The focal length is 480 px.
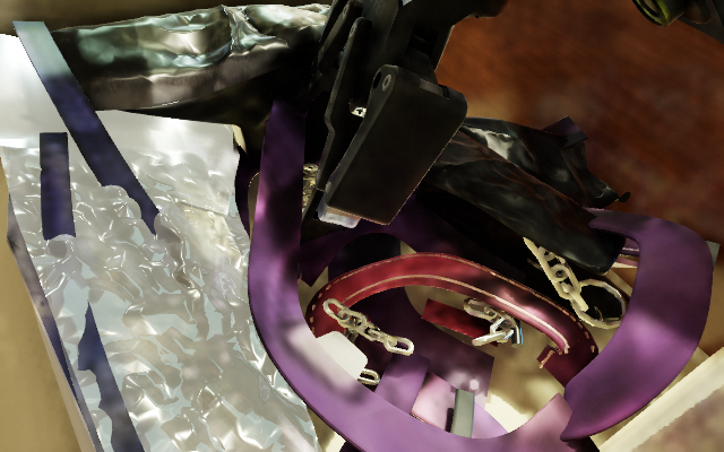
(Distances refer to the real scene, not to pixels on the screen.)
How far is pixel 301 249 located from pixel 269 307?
57 millimetres

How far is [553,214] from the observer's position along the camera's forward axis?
205 millimetres

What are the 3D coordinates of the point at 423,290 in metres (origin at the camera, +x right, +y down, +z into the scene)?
(0.032, 0.034, 0.251)

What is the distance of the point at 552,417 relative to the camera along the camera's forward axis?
0.520 feet

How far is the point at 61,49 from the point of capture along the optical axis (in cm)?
21.7

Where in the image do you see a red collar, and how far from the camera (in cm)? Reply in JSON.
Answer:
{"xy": [526, 305], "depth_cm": 20.3}

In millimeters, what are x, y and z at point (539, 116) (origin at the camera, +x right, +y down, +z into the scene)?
(122, -75, 329)

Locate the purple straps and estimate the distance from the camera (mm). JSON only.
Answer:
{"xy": [574, 297], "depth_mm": 245}

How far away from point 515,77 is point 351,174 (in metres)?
0.23

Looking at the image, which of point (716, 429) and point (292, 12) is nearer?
point (716, 429)

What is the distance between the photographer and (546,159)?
0.878ft

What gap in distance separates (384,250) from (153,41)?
15.7cm

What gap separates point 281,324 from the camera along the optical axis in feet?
0.54

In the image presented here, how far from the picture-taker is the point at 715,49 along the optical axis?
241 millimetres

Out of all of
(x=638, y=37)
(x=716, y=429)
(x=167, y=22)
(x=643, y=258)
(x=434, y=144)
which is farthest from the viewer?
(x=638, y=37)

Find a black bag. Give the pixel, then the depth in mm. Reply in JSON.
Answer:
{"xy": [475, 177], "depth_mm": 209}

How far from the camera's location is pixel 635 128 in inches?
11.01

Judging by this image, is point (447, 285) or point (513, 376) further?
point (513, 376)

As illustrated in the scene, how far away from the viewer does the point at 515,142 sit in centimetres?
25.8

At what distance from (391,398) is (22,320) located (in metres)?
0.14
